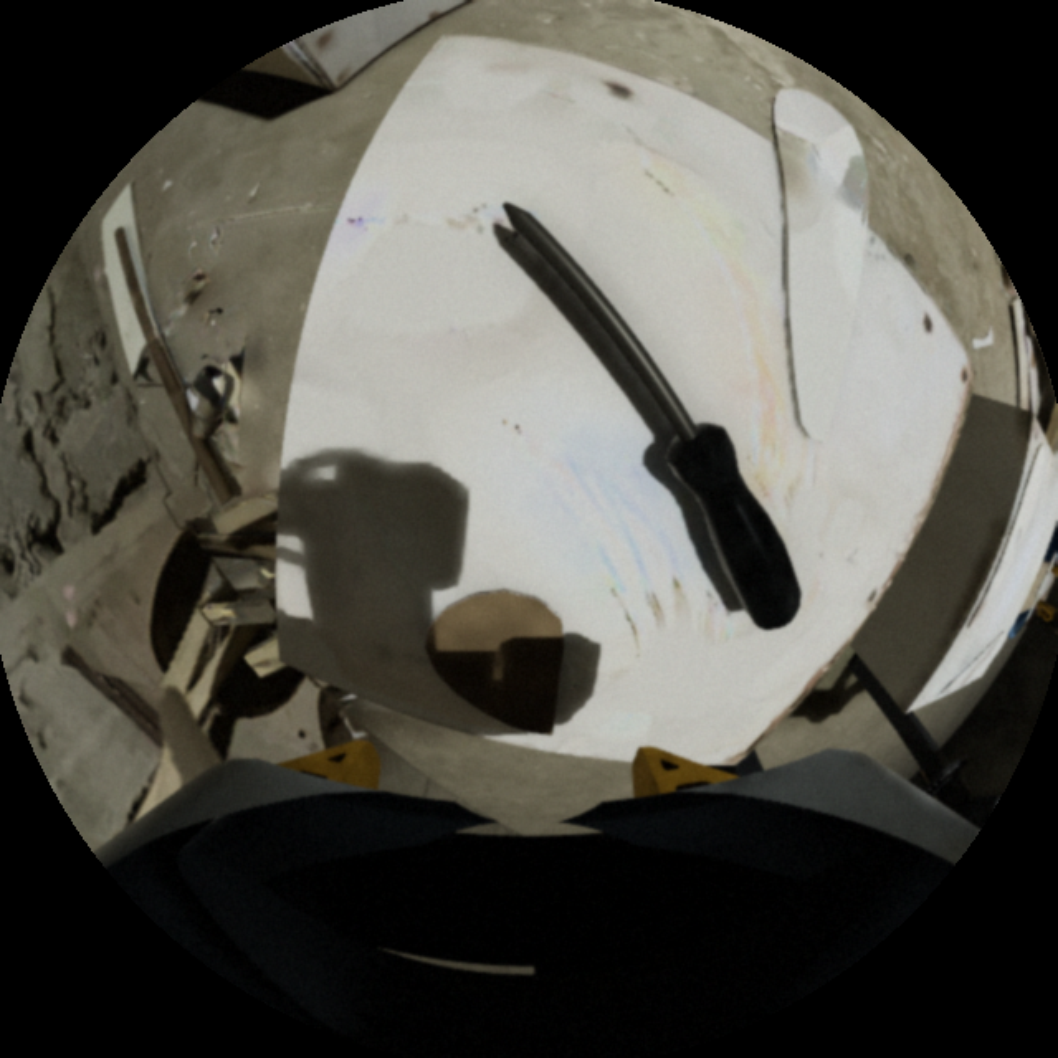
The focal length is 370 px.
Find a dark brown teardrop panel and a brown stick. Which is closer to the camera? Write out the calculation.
Dark brown teardrop panel: pixel (498, 632), depth ≈ 14.3 cm
Brown stick: pixel (179, 405), depth ≈ 33.7 cm
Depths: 14.3 < 33.7
Answer: dark brown teardrop panel
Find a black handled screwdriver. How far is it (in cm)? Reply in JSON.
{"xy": [711, 481], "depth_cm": 9.9}
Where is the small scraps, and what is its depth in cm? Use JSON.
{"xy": [207, 407], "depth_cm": 35.5}
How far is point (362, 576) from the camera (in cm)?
13.6
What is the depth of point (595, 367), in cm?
10.5
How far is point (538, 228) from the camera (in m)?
0.076
